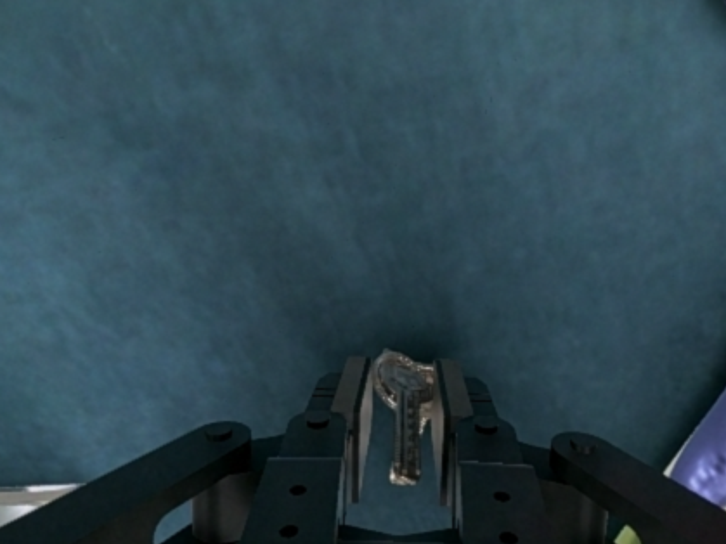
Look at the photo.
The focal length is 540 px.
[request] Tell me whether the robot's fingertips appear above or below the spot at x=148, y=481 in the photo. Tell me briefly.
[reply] The robot's fingertips appear above the spot at x=148, y=481 in the photo.
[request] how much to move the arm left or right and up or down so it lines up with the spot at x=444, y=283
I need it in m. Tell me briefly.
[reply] Move 0.012 meters right and 0.031 meters up.
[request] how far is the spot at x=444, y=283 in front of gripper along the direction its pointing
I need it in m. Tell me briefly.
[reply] 0.009 meters ahead.
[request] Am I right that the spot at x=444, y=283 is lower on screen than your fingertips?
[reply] No.
